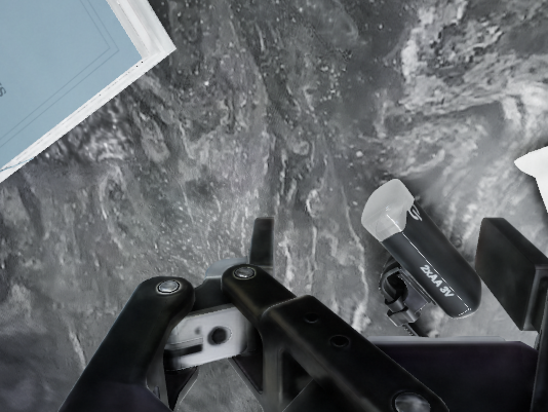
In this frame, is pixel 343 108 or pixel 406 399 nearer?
pixel 406 399

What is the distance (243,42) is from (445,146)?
13.0 cm

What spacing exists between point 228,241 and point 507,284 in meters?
0.21

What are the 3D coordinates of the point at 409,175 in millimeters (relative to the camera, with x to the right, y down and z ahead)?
(80, -18, 263)

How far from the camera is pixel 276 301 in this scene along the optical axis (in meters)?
0.10

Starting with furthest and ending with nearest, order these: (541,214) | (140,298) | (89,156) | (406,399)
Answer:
1. (89,156)
2. (541,214)
3. (140,298)
4. (406,399)

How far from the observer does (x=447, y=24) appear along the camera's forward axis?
22.7 cm

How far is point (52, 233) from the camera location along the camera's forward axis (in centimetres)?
37.3

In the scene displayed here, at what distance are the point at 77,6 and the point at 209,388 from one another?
301mm

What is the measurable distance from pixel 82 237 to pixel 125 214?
5.1cm

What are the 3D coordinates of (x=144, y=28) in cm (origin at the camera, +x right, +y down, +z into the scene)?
(-7.6, -10.5, 26.7)

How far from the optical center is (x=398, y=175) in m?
0.27

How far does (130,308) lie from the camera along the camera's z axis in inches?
4.02

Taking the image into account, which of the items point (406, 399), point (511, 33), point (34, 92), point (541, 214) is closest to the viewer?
point (406, 399)

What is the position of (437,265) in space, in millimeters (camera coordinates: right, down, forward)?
(88, 32, 240)

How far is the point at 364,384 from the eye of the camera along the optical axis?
7.4 cm

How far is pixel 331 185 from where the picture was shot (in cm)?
28.0

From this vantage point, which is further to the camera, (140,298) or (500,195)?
(500,195)

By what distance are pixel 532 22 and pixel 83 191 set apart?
309mm

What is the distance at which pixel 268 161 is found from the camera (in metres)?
0.29

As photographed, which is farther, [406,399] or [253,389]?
[253,389]

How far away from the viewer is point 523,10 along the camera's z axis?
21.5cm

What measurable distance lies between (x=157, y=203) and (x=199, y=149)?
0.188 ft
